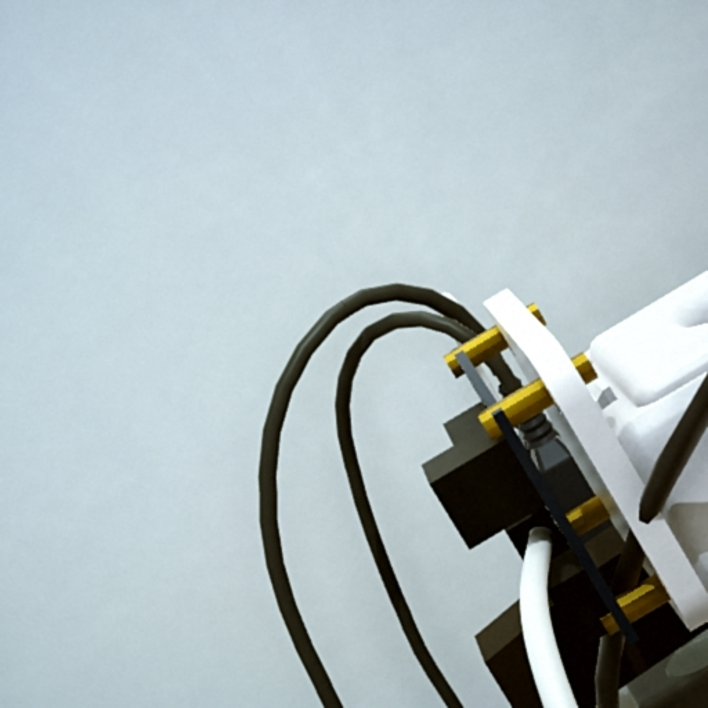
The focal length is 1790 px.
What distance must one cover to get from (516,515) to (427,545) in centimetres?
24.6

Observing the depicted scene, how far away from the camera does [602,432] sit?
0.216 meters

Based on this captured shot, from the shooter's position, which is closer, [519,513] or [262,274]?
[519,513]

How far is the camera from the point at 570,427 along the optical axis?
22.1 cm

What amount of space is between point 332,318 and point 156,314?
102 mm

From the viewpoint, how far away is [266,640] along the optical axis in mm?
469

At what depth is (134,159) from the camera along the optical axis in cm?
44.2

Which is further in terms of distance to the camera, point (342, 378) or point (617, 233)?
point (617, 233)

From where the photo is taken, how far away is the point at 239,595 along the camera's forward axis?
18.36 inches

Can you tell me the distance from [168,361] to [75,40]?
0.082 m

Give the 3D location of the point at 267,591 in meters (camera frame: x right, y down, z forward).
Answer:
(-0.022, 0.062, 0.466)

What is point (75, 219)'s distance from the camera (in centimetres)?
44.4

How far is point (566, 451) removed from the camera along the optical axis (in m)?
0.355

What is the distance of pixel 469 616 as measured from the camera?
47.1cm

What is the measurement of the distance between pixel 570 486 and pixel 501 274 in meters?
0.108

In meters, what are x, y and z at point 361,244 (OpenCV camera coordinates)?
(0.002, -0.028, 0.450)

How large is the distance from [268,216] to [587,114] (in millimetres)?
83

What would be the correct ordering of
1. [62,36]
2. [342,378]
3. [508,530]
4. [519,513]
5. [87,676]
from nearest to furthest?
[519,513] → [508,530] → [342,378] → [62,36] → [87,676]

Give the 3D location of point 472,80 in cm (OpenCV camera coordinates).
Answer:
(2.9, -6.7, 44.3)

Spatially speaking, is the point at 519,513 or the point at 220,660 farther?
the point at 220,660

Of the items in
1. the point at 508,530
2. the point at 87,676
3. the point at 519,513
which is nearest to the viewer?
the point at 519,513

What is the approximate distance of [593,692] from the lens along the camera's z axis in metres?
0.280

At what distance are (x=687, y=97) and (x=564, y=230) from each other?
0.045m
